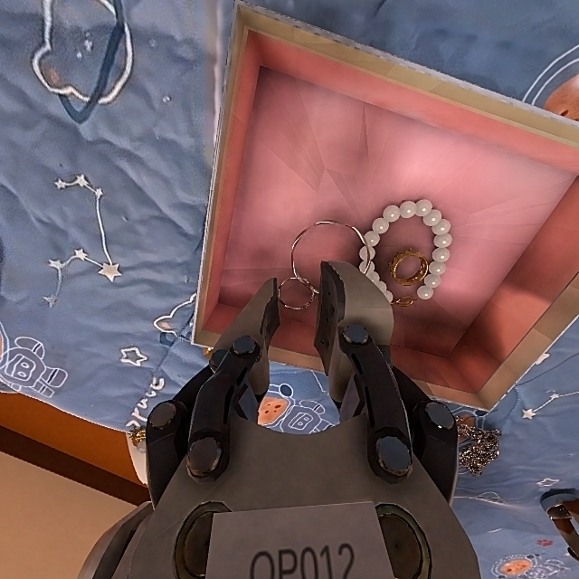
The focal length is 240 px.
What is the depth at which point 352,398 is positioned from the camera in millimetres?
78

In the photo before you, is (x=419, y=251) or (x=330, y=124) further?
(x=419, y=251)

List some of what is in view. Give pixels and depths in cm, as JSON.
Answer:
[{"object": "white pearl bracelet", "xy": [435, 218], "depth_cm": 14.6}, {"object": "gold ring", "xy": [402, 256], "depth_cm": 15.7}, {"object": "silver chain necklace", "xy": [485, 460], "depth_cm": 25.8}]

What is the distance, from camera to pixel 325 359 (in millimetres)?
124

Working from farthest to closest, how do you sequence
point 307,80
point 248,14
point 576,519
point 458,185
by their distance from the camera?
point 576,519, point 458,185, point 307,80, point 248,14

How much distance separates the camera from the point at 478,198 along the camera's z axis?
0.151m

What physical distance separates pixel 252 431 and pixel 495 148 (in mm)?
191

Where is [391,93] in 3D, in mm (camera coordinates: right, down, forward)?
(47, -91, 112)

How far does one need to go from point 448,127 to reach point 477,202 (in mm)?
51

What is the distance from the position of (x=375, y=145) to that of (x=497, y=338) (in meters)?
0.153

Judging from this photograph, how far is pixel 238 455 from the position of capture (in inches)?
2.39

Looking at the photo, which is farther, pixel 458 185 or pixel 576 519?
pixel 576 519

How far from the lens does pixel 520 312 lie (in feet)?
0.510

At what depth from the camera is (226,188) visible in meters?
0.126

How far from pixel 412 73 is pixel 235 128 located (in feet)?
0.249

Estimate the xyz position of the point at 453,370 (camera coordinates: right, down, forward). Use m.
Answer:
(0.130, 0.064, 0.190)

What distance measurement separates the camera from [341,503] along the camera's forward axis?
5.4 centimetres

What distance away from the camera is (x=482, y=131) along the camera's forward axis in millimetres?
122
